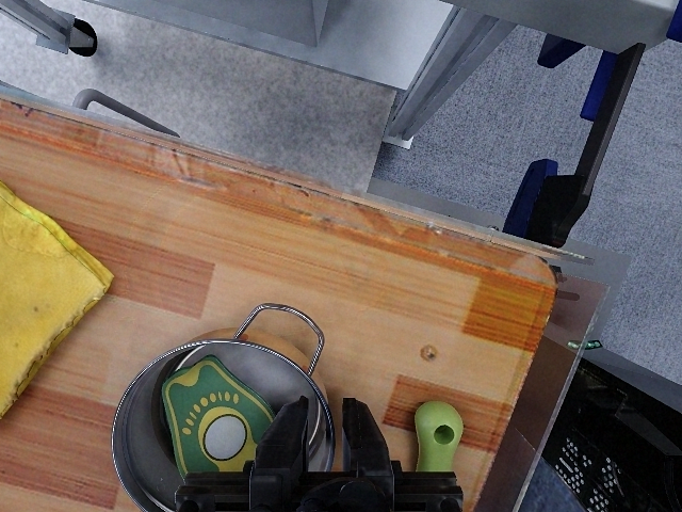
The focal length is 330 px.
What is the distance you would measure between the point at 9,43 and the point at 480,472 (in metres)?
1.014

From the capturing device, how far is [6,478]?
18.3 cm

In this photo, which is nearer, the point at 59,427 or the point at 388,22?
the point at 59,427

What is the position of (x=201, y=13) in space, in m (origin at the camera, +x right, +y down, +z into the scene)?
(-0.194, -0.339, 0.463)

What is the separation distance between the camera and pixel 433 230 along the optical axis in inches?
6.73

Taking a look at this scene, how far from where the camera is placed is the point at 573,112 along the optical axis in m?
0.679

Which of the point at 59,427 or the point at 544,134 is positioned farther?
the point at 544,134

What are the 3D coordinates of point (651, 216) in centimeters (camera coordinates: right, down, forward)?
(66.2, -8.5, 70.6)

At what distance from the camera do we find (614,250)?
0.713 meters

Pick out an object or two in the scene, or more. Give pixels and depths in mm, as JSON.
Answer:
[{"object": "spatula", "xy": [433, 435], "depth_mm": 164}]

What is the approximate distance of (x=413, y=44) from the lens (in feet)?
1.571

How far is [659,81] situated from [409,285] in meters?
0.873

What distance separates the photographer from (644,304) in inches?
28.65

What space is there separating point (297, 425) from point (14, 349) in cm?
15.4

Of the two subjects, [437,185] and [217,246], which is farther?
[437,185]

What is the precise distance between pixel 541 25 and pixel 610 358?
0.498 m

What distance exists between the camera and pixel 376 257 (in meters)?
0.172

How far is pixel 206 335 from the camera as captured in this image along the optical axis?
0.162m
